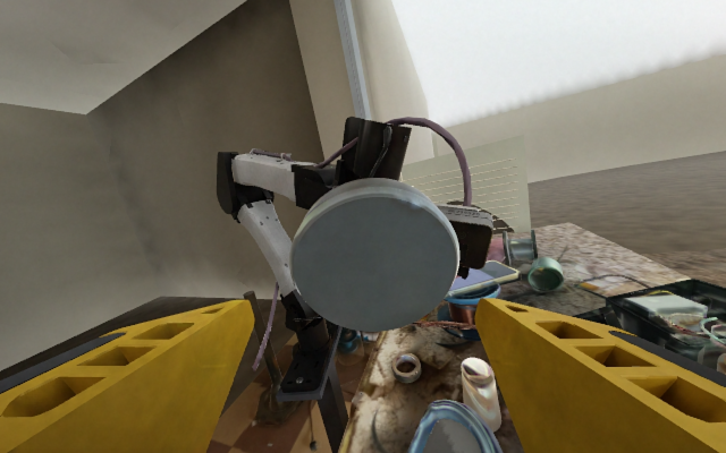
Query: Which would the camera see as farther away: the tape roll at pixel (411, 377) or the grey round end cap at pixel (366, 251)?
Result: tape roll
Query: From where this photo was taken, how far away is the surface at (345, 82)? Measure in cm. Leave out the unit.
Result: 126.9
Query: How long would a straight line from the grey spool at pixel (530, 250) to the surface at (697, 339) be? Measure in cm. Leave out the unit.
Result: 32.6
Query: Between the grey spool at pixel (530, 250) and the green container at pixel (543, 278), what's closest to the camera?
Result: green container
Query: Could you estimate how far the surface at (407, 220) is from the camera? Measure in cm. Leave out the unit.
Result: 9.0
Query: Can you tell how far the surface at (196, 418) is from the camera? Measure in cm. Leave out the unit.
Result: 6.5
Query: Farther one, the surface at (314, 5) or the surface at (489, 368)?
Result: surface at (314, 5)
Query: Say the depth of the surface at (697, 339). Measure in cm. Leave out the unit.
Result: 27.8
